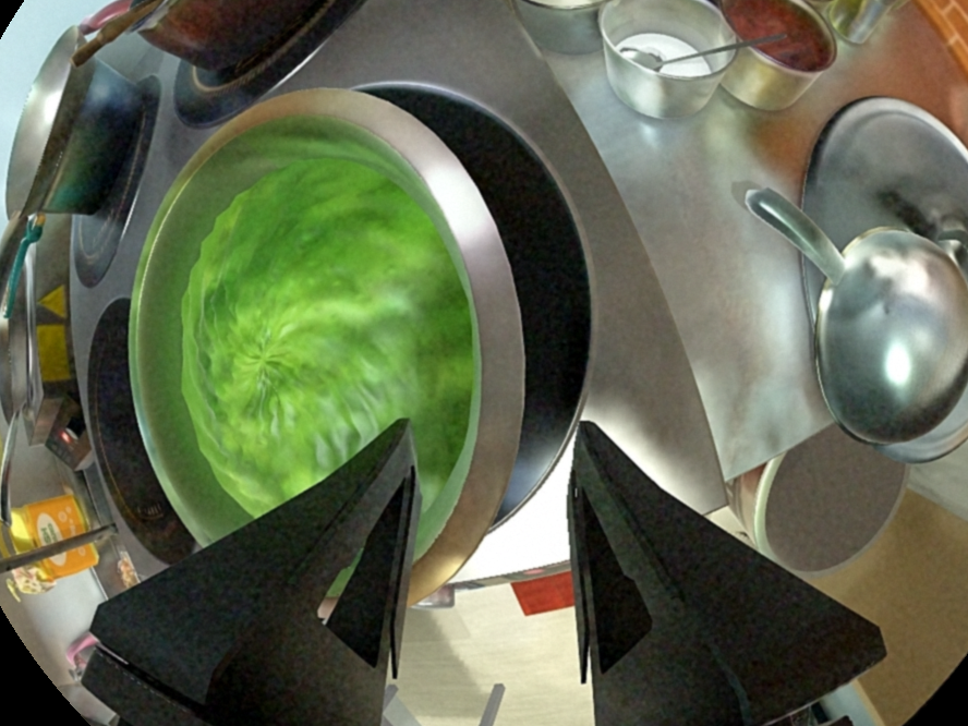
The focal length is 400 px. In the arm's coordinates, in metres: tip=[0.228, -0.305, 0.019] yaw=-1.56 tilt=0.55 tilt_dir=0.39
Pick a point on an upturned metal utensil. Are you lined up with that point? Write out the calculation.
Upturned metal utensil: at (872, 304)
Spot straight below the gripper: (494, 439)
Error right in the image ≈ 0.256 m
Error up in the image ≈ 0.048 m
Image right, in the arm's axes = (cos(yaw), sin(yaw)) = (cos(-1.56), sin(-1.56)) = (0.011, -1.000)
Image up, in the arm's axes = (-sin(yaw), cos(yaw)) = (1.000, 0.011)
Move = error right × image right + error up × image up = 0.256 × (0.011, -1.000) + 0.048 × (1.000, 0.011) = (0.051, -0.255) m
New position = tip + move = (0.228, -0.305) + (0.051, -0.255) = (0.279, -0.560) m
Distance to move = √(0.051² + (-0.255)²) = 0.260 m
Lined up (within 0.02 m)? 0.260 ≥ 0.02, so no
